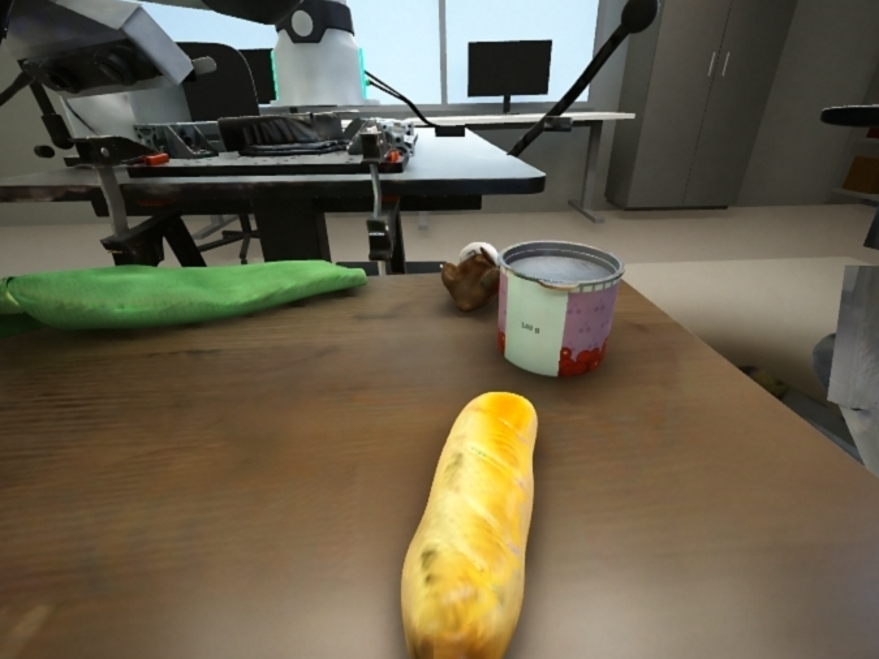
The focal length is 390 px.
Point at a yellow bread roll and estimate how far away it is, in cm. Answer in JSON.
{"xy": [446, 621], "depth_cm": 9.0}
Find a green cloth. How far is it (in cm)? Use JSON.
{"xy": [150, 291], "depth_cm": 25.3}
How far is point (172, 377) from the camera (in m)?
0.212
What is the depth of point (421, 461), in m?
0.159
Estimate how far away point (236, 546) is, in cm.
12.9
